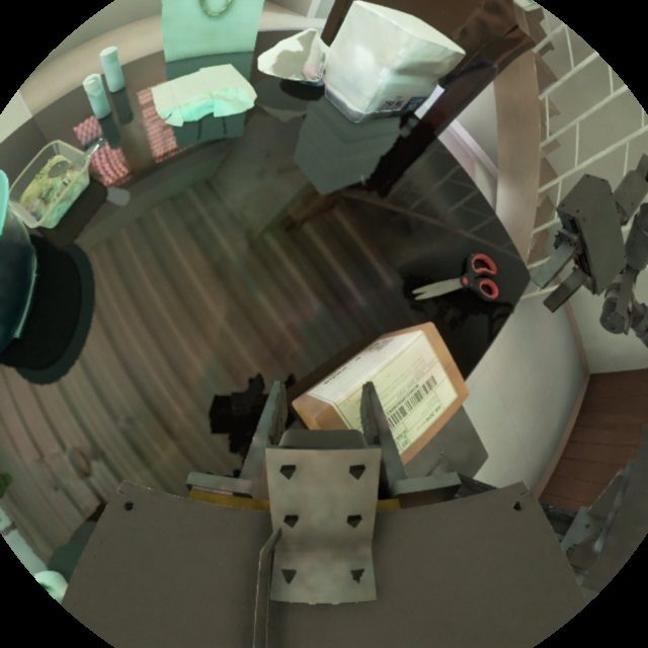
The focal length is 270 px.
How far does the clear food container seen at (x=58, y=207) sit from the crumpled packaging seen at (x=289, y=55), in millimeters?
407 millimeters
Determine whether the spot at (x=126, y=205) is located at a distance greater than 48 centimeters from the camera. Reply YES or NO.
NO
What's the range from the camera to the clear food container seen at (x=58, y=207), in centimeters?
18.6 centimeters
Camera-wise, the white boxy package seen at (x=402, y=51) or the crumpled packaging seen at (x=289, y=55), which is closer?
the white boxy package
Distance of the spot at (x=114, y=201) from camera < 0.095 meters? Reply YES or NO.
NO
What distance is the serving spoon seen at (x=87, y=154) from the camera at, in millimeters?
185 millimeters
